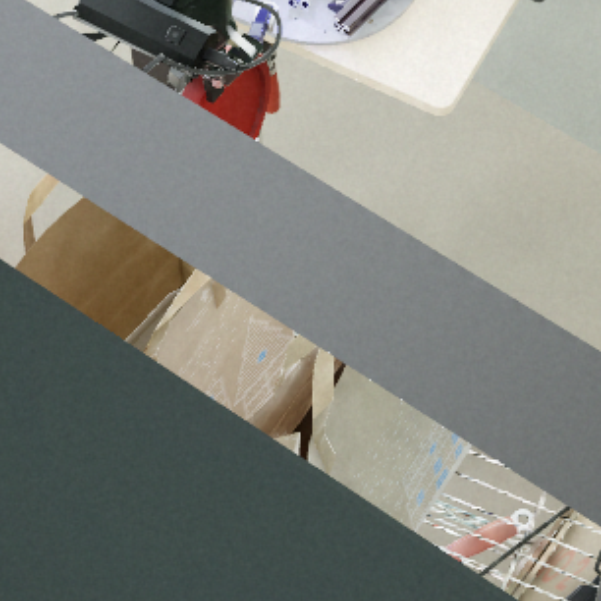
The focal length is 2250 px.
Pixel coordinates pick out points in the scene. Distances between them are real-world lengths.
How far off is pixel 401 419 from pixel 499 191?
158.9cm

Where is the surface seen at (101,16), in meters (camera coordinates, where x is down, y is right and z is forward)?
(-0.250, -0.175, 1.975)

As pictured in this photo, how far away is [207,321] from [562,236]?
5.313 feet

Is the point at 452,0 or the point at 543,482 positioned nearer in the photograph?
the point at 543,482

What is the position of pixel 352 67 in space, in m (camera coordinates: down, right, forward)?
(-0.283, 0.063, 2.733)

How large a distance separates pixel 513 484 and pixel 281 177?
8.672 feet

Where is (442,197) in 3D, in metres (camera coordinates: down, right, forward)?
(-0.177, 0.244, 3.856)

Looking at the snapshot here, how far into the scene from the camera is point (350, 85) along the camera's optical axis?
13.029 ft

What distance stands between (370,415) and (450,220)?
1597mm

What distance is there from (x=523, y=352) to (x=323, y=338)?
0.085m

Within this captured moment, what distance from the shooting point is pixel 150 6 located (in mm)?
1967

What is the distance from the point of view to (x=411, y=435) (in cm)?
235.4

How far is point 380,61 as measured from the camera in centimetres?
273.7

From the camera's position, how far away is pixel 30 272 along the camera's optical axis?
89.73 inches

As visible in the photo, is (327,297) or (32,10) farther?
(32,10)

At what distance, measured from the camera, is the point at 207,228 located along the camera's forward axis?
3.230 feet

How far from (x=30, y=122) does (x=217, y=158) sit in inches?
3.41

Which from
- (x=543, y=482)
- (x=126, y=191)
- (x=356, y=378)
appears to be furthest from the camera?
(x=356, y=378)

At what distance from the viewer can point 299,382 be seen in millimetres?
2310

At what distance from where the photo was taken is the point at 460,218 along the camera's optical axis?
383.4 centimetres

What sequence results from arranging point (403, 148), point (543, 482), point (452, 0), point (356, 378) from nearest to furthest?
point (543, 482)
point (356, 378)
point (452, 0)
point (403, 148)

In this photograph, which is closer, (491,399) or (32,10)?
(491,399)

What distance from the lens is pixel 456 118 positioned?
3934mm
